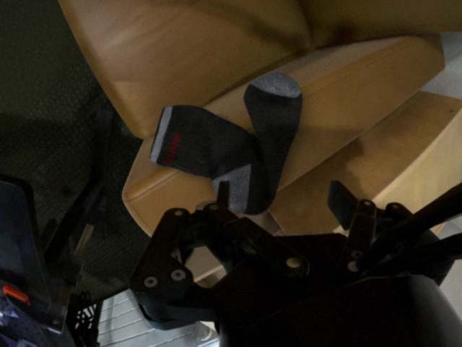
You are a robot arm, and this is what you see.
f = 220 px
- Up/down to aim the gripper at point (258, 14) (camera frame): up
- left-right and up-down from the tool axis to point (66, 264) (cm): 31.3 left, then 17.3 down
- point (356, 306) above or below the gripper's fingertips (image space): below
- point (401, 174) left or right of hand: right
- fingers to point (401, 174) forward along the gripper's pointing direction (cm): 12.2
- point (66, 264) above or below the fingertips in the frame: below
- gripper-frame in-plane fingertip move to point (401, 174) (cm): 23.5 right, then 3.6 down
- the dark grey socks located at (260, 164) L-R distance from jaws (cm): 0.7 left
